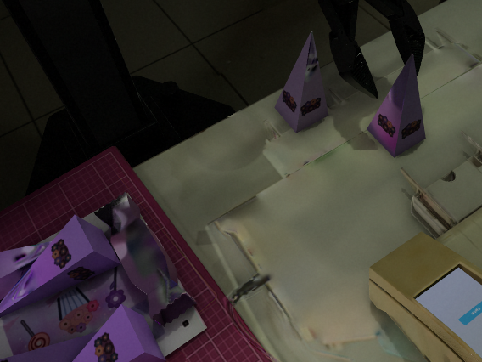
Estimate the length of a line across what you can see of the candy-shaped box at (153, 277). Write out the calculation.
Real size ≈ 15.6 cm
Endpoints: (109, 203), (178, 317)
Apparent size = √((178 - 109)² + (317 - 203)²) = 133 px
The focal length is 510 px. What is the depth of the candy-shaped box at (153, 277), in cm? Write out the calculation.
Distance = focal length × real size / apparent size = 510 × 15.6 / 133 = 59.8 cm
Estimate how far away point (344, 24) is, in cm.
61.2
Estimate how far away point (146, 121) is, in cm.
119.0
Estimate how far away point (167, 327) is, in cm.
55.4
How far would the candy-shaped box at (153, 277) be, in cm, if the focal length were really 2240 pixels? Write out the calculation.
Distance = focal length × real size / apparent size = 2240 × 15.6 / 133 = 262.7 cm
